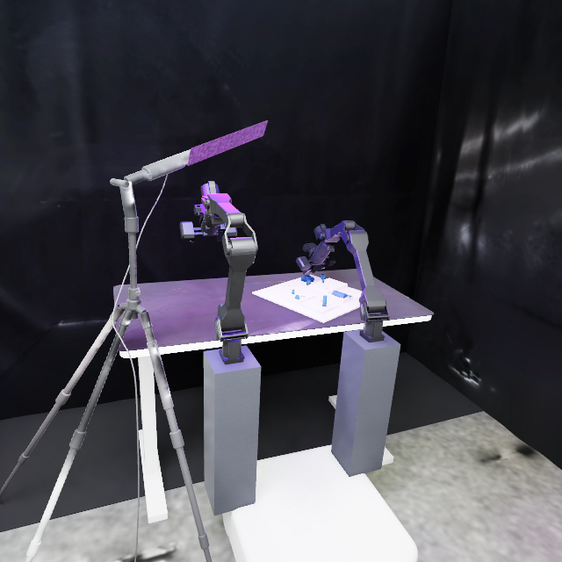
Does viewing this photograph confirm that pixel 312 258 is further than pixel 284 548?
Yes

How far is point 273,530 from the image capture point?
1387 millimetres

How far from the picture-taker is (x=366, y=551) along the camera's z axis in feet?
4.378

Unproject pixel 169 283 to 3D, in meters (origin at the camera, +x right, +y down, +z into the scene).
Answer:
(-0.488, 0.010, 1.941)

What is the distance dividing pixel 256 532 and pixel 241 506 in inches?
4.30

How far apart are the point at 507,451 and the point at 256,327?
146.1 cm

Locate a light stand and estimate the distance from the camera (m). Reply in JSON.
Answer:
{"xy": [132, 304], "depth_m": 1.309}

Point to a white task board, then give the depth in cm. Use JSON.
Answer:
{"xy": [321, 314], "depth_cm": 168.2}

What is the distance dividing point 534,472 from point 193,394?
1.695 m

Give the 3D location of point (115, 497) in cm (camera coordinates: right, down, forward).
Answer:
(-65.1, 85.2, 175.2)

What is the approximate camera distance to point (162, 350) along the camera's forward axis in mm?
1399

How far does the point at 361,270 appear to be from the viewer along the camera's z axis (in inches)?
61.00

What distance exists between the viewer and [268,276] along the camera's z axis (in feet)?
6.893

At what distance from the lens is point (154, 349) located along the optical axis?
1305 millimetres

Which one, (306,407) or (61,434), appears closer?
(61,434)

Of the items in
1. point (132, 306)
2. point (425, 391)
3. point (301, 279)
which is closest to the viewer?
point (132, 306)

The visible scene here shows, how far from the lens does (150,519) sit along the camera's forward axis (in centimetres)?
164.7

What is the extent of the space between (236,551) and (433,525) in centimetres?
78.6

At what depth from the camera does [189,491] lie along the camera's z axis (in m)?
1.303
